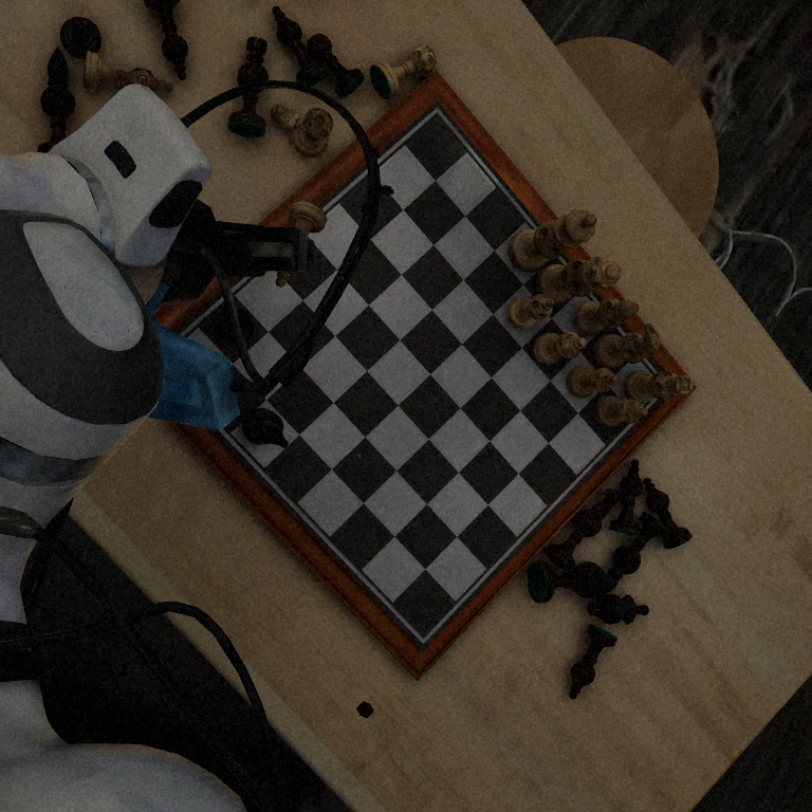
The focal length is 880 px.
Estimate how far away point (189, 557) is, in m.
0.729
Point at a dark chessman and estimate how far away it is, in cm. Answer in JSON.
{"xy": [625, 555], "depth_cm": 80.7}
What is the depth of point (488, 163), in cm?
77.8
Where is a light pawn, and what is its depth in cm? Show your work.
Location: (298, 213)
Edges: (290, 207), (324, 226)
Apparent size = √((324 − 290)² + (226 − 207)²) = 39 px
Physical size ≈ 2.8 cm
Distance = focal length × physical size ÷ apparent size = 880 × 2.8 ÷ 39 = 63.2 cm
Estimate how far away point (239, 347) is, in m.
0.495
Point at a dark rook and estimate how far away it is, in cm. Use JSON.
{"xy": [246, 124], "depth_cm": 71.5}
